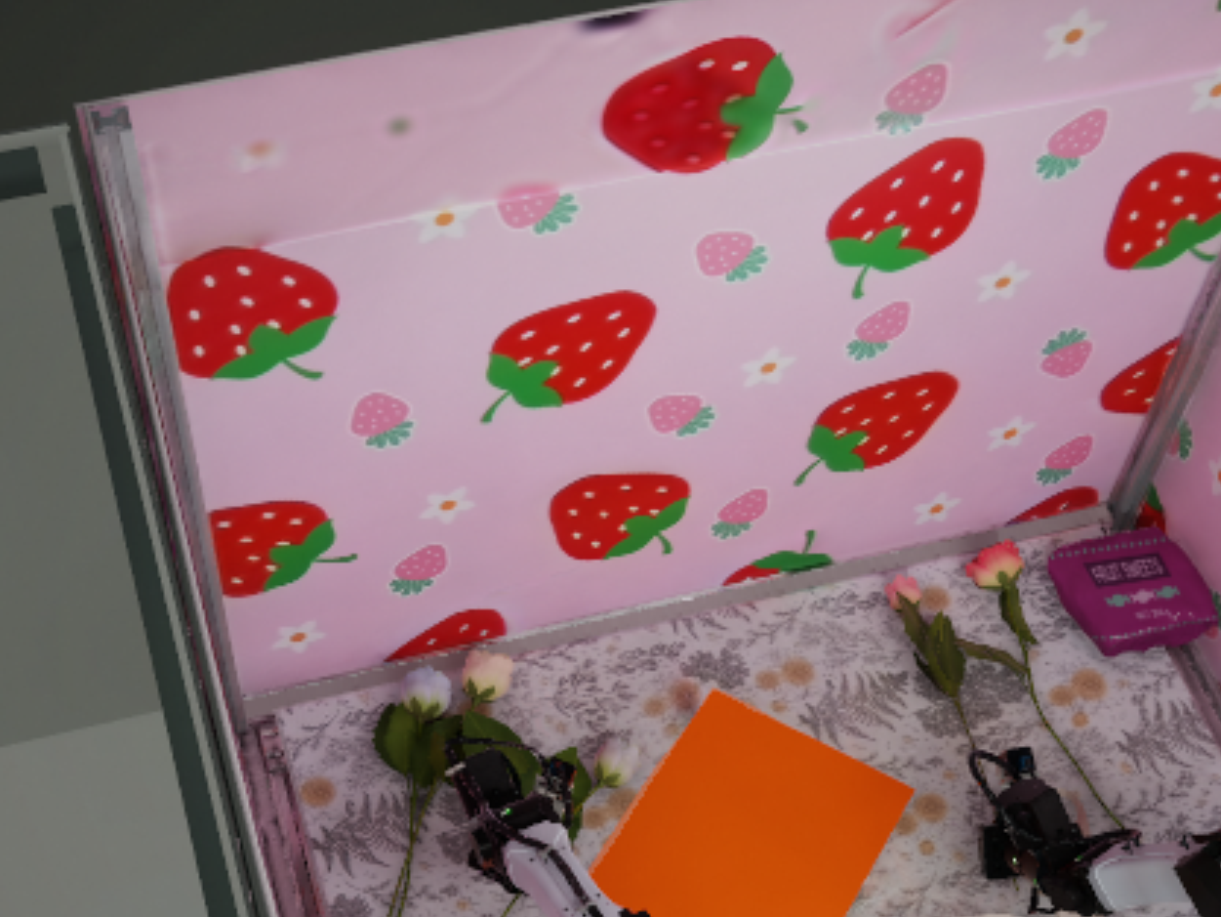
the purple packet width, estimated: 18 cm
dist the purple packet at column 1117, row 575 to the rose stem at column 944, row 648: 25 cm
